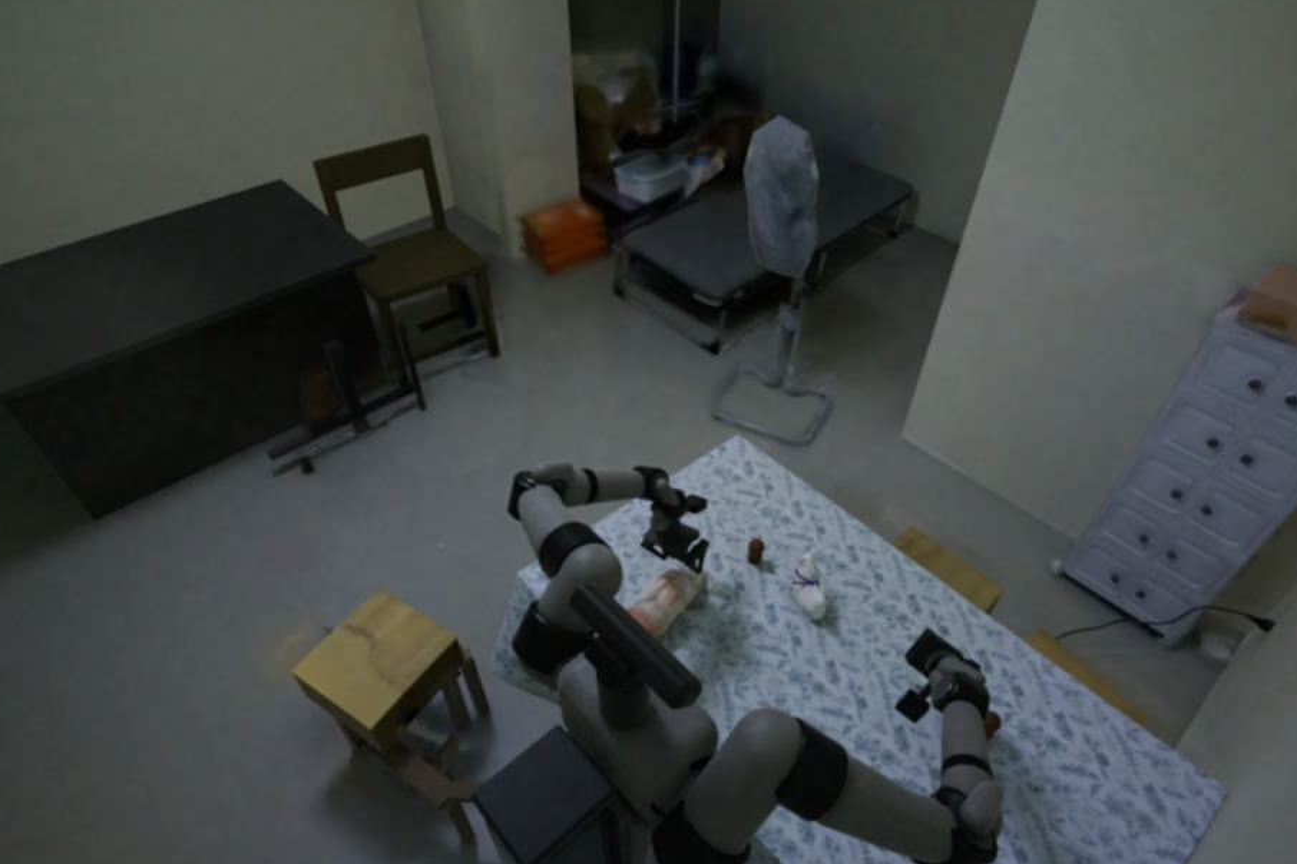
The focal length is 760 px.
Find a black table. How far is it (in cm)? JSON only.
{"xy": [89, 354], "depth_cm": 226.4}
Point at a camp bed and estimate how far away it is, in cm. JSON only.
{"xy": [721, 298], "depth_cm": 331.6}
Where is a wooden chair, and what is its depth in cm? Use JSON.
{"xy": [433, 278], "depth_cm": 305.7}
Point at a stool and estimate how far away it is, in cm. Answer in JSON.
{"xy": [373, 702], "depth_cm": 178.0}
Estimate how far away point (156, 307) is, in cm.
244.6
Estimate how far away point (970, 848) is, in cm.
83.0
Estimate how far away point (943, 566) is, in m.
2.073
